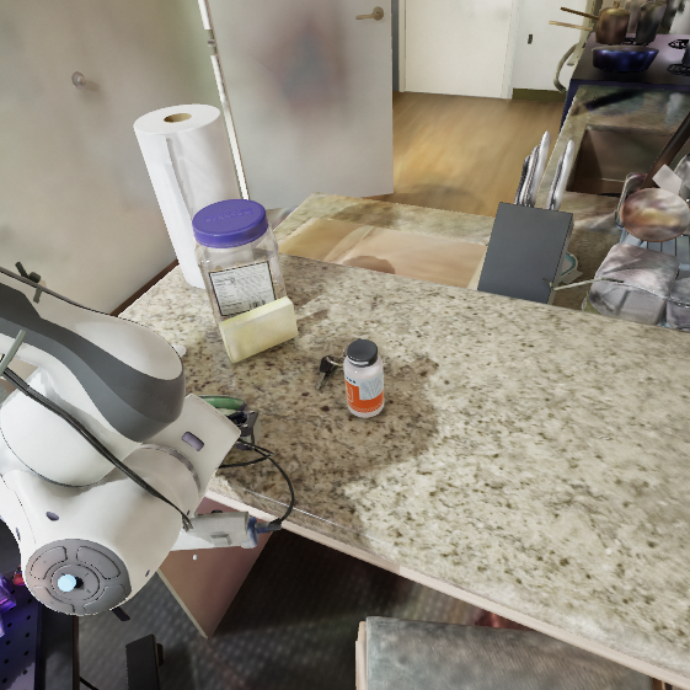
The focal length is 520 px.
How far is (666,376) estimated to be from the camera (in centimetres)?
72.5

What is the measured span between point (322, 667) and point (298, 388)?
3.192 ft

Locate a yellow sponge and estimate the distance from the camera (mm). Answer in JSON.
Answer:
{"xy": [272, 322], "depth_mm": 808}

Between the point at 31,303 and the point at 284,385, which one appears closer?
the point at 31,303

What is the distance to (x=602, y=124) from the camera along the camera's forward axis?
170.4cm

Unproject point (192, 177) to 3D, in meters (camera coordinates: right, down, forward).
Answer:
(-0.240, -0.263, 0.833)

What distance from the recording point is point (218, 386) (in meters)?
0.78

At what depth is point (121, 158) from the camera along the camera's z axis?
90.10 inches

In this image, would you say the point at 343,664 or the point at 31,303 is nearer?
the point at 31,303

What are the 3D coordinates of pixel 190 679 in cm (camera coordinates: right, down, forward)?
(-40.3, 87.0, 135.4)

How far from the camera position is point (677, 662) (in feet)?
1.55

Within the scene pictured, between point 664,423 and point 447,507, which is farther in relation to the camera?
point 664,423

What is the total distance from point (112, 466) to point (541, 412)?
52.7 cm

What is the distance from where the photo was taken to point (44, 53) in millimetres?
1893

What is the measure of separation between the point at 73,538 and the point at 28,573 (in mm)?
43

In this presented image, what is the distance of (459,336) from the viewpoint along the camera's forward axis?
821 millimetres

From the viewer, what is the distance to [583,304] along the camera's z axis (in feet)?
3.32

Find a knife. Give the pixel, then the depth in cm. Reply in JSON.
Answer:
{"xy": [533, 183], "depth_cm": 88.7}

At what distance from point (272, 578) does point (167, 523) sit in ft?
4.09
